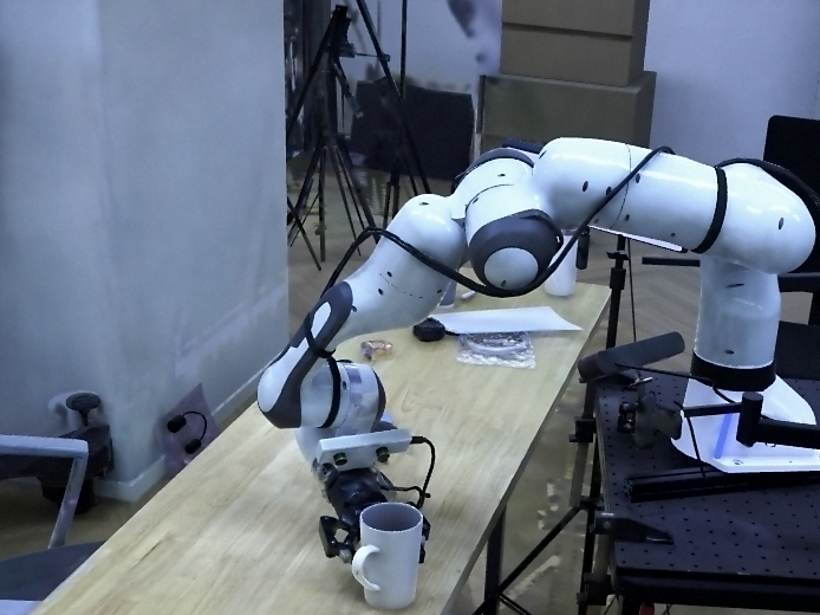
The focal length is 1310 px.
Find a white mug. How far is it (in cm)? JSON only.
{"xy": [392, 532], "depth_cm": 173.1}
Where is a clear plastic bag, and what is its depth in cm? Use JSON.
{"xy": [502, 350], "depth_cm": 265.9}
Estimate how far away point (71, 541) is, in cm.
320.0
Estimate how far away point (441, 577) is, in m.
1.881
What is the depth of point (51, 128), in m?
3.020
